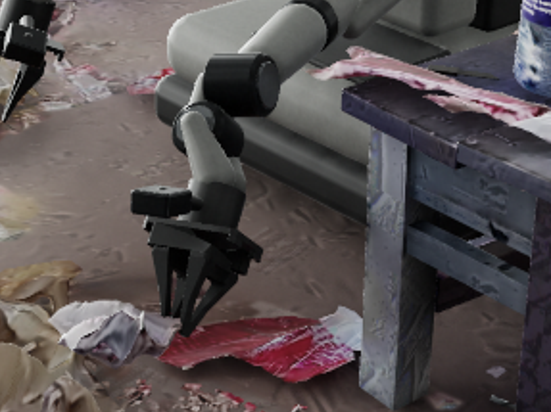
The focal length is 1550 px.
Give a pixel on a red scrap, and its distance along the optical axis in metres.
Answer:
(281, 349), 1.594 metres

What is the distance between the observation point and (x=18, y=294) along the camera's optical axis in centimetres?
166.7

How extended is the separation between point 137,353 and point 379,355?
25.1 centimetres

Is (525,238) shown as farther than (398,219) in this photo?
No

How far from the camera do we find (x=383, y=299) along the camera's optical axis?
58.91 inches

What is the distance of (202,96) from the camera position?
1.526 meters

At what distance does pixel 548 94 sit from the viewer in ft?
4.645

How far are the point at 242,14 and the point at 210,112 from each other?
0.486m

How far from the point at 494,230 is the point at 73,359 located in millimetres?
463

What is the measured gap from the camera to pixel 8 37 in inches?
64.50

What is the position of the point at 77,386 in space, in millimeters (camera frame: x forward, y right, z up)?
(1445, -182, -166)

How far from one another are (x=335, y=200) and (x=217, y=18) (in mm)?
310

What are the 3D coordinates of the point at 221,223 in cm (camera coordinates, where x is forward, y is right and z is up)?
(146.4, -5.1, -1.6)

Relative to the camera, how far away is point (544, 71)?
1.404 meters

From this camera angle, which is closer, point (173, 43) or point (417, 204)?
point (417, 204)

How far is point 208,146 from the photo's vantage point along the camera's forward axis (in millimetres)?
1478

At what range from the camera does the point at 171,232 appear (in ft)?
4.803
